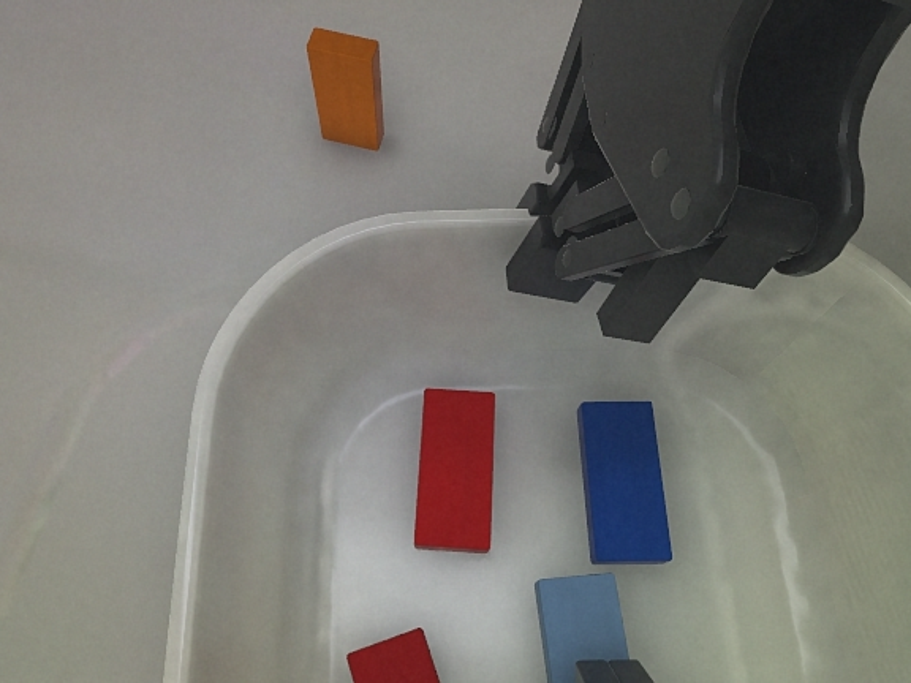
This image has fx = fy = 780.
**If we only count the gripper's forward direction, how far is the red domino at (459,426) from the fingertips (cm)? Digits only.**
2.6

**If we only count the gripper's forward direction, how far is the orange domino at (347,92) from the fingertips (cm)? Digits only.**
5.1

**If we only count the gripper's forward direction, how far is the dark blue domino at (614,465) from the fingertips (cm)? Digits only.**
2.2

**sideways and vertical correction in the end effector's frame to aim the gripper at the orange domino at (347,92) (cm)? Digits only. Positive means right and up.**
(-6.4, 15.6)

